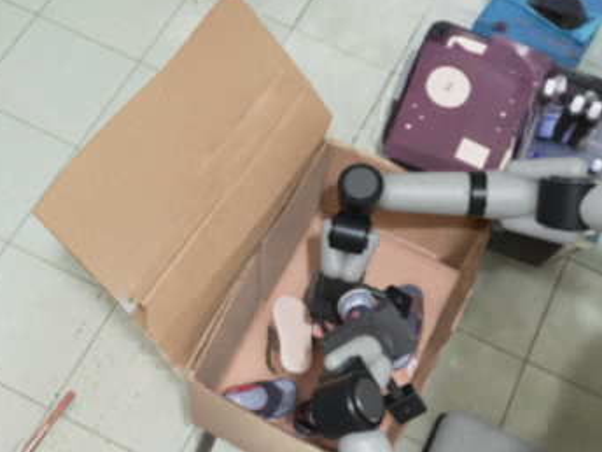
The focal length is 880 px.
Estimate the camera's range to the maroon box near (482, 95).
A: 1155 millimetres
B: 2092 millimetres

B

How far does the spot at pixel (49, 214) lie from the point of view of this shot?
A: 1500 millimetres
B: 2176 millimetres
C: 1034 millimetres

C

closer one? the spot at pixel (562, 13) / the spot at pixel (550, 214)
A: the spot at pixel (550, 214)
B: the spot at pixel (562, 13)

A

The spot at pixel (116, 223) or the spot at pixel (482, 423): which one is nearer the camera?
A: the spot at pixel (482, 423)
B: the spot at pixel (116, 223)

B

